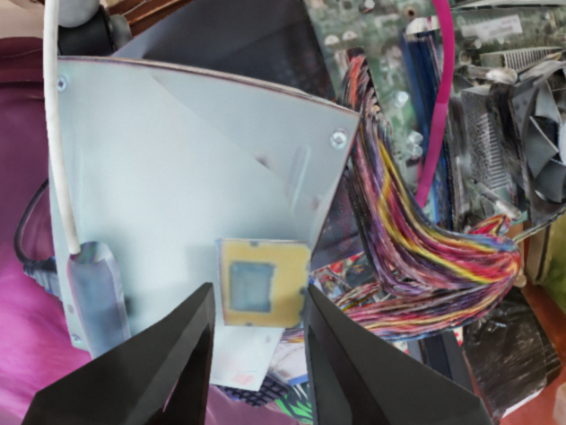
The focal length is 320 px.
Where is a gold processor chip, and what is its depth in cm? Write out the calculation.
Position in the image: (244, 265)
Edge pixels: (218, 282), (308, 284)
Size in the image = √((308 − 218)² + (284 − 282)²) = 90 px
True size ≈ 3.0 cm
Depth = focal length × true size ÷ size in the image = 320 × 3.0 ÷ 90 = 10.7 cm
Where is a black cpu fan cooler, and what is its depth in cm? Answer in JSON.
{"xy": [537, 150], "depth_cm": 11.7}
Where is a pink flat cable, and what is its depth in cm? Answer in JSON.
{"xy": [446, 25], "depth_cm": 10.0}
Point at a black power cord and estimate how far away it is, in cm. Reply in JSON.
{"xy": [21, 254], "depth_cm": 15.8}
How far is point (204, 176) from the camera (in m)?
0.11
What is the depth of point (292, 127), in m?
0.10
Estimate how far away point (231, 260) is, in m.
0.10
